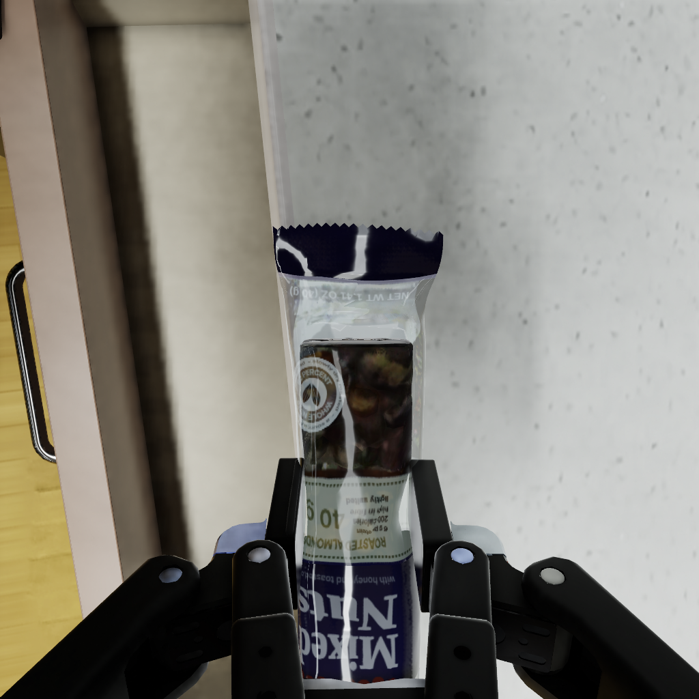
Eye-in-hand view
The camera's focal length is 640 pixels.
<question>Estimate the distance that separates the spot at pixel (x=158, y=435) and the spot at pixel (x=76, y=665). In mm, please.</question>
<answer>It comes to 284 mm.</answer>
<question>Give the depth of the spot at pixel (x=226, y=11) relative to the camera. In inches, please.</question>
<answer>About 13.6 in from the camera.</answer>
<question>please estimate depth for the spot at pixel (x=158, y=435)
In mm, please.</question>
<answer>Looks like 388 mm.</answer>
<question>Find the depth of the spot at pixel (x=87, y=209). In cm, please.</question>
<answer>I'd say 29.1 cm.</answer>
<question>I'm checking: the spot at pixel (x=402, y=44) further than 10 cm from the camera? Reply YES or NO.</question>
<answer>YES.</answer>
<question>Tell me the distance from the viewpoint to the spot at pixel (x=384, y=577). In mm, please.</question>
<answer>Roughly 175 mm.</answer>
